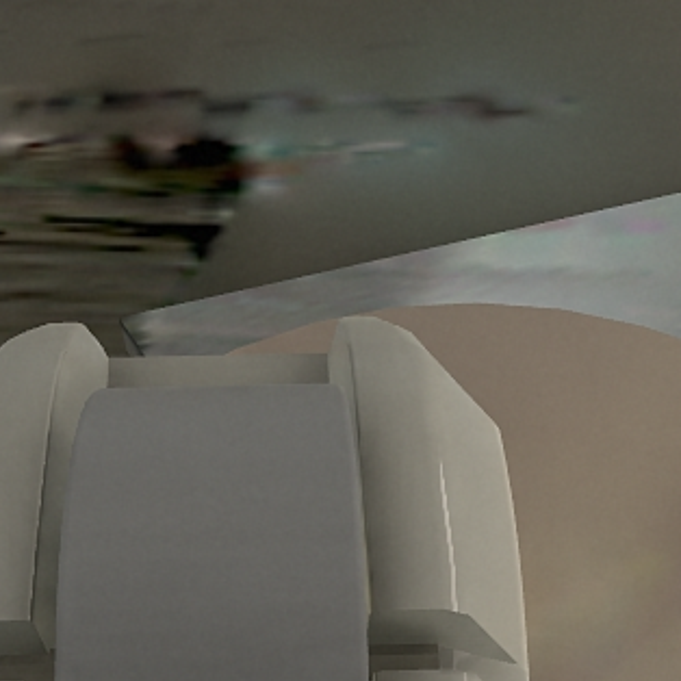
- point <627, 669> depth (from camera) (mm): 165
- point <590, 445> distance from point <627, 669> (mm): 35
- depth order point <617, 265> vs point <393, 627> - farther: point <617, 265>
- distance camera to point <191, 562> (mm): 70
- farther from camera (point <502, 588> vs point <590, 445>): point <590, 445>
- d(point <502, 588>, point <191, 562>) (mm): 32
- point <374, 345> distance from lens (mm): 101
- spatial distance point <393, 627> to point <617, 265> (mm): 290
